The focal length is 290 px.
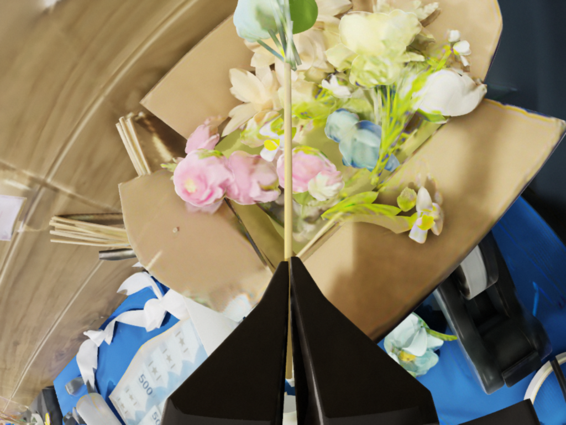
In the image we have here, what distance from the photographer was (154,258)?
0.649 ft

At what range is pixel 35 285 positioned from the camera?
28.5 centimetres

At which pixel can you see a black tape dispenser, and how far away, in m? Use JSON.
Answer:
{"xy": [506, 325], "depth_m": 0.164}

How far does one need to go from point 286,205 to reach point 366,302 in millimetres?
78

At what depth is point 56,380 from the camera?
0.462 meters

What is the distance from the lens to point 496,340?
161 millimetres

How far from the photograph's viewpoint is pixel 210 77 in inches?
9.28

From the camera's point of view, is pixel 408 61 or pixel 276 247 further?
pixel 276 247

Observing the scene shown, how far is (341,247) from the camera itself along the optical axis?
0.596ft

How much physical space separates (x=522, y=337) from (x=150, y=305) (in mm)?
433

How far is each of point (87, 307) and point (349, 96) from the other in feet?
1.532

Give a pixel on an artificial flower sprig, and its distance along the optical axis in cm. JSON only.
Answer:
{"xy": [417, 223], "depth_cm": 13.4}

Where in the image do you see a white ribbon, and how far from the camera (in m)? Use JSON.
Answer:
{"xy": [172, 299], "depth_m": 0.314}

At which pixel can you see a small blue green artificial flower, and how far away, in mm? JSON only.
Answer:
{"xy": [364, 151], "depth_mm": 194}

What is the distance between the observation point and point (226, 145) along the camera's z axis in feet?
0.924

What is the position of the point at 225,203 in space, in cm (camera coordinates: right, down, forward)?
(-4.7, -0.7, 23.7)

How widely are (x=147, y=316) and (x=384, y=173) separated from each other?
0.365m

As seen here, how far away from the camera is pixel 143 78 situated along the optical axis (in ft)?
0.714

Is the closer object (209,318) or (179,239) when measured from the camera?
(179,239)

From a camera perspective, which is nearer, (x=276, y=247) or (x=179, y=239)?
(x=179, y=239)

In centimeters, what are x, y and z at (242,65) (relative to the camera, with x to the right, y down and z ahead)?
(-3.7, -13.3, 24.0)
